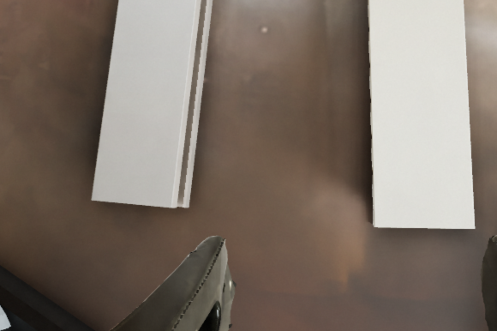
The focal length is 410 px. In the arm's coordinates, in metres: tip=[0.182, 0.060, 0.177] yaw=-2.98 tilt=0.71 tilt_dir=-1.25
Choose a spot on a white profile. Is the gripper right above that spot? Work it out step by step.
White profile: pixel (152, 156)
Spot straight below the gripper: (362, 230)
Offset right in the picture ≈ -0.097 m
Offset up in the picture ≈ 0.035 m
Picture right, in the arm's axes = (cos(yaw), sin(yaw)) = (cos(-2.98), sin(-2.98)) = (-0.987, -0.161)
Picture up, in the arm's axes = (-sin(yaw), cos(yaw)) = (0.161, -0.987)
Move = offset right × picture right + offset up × picture up = -0.097 × (-0.987, -0.161) + 0.035 × (0.161, -0.987) = (0.101, -0.019) m
Target = tip + move = (0.182, 0.060) + (0.101, -0.019) = (0.283, 0.041) m
Length of the move = √(0.101² + (-0.019)²) = 0.103 m
Lined up (within 0.02 m)? 0.103 ≥ 0.02, so no
